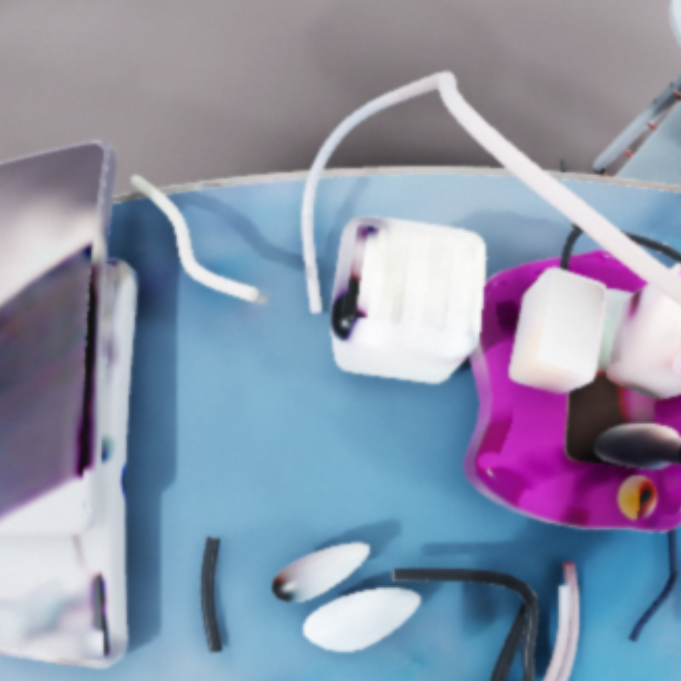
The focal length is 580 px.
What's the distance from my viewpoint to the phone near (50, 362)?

20.1 cm.

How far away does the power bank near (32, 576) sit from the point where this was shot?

19.1 cm.

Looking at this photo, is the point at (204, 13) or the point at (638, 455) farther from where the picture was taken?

The point at (204, 13).

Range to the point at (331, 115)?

110.0 cm.

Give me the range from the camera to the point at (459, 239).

17.4 cm.

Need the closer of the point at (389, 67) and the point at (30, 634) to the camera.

The point at (30, 634).

